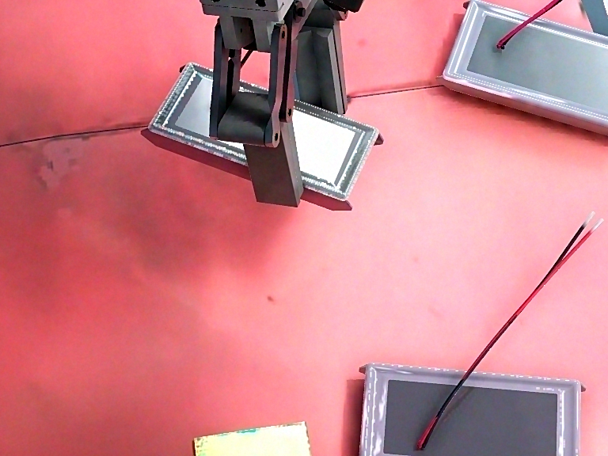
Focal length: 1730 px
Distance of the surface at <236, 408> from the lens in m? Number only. 0.900
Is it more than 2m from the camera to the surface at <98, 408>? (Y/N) N
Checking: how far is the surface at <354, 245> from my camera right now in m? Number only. 0.946
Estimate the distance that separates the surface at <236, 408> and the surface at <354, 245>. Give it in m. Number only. 0.115
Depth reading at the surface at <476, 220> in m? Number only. 0.955
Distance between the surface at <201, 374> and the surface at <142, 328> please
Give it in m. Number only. 0.041
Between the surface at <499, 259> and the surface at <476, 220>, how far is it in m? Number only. 0.027
